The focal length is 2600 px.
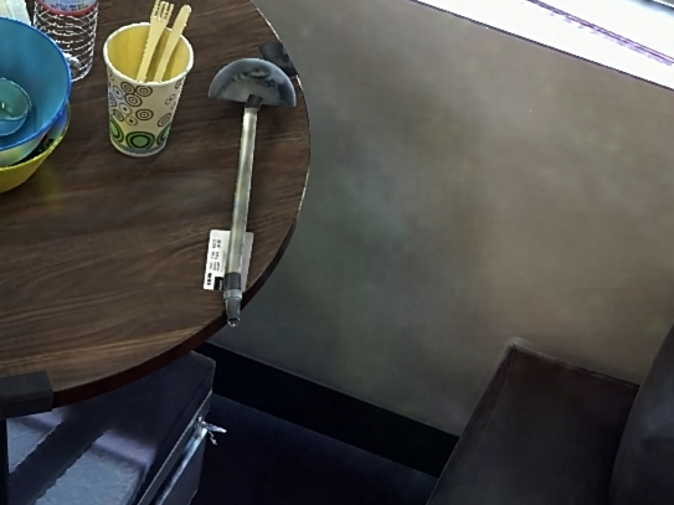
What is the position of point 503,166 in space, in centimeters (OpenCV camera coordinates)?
(20.7, -10.7, 324.9)

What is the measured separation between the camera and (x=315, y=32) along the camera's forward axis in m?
3.212

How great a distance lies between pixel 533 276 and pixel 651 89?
0.373m

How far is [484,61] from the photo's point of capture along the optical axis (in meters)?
3.146

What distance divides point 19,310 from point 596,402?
108.7cm

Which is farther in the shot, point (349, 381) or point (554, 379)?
point (349, 381)

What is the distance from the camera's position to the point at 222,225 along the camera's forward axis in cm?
255.2

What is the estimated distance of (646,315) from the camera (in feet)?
10.934

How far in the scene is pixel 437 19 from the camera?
3128 mm

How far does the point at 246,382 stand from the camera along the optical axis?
3.697 meters

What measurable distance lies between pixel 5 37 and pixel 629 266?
1.028 meters

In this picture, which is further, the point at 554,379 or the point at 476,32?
the point at 554,379

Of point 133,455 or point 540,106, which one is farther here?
point 540,106

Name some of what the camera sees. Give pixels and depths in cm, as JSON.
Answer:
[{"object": "teal scoop", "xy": [1, 96], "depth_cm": 256.4}, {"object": "wooden fork", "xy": [155, 24], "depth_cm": 256.2}, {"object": "ladle", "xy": [236, 254], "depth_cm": 250.5}]

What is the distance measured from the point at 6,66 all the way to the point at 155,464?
21.54 inches

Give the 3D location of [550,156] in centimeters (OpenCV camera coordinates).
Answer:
(26.3, -11.8, 321.0)

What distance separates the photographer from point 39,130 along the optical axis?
2.471m

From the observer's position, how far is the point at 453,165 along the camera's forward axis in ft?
10.755
